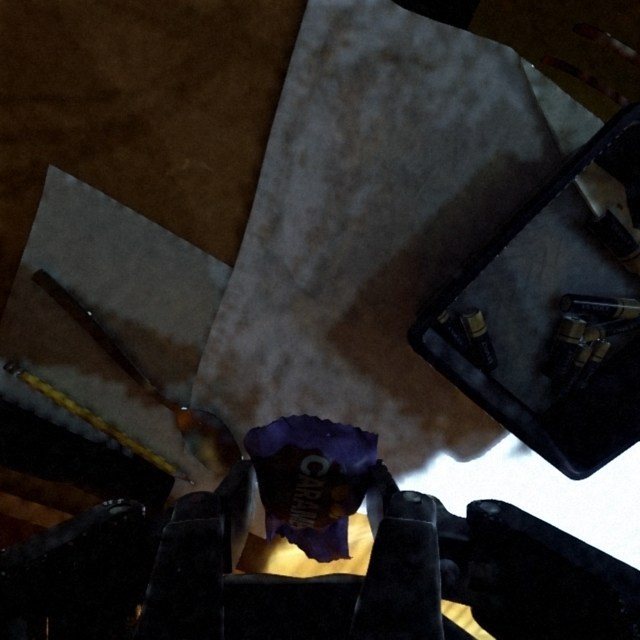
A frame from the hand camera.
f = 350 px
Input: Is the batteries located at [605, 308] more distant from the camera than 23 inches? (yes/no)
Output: no
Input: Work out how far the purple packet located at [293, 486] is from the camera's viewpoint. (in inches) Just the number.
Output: 4.9
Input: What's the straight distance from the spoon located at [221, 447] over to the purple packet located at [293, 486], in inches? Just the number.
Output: 7.3
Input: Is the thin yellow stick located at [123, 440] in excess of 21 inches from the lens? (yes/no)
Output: no
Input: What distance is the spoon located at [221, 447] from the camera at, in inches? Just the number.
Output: 11.3
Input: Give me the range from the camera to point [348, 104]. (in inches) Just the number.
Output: 8.5
